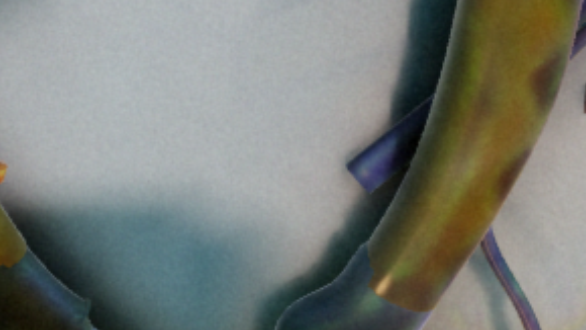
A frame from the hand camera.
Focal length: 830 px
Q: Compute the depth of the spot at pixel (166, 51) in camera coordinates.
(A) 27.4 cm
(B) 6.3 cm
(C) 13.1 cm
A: C
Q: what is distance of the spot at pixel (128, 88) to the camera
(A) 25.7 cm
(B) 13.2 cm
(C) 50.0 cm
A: B
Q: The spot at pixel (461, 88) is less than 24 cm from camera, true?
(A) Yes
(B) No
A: A
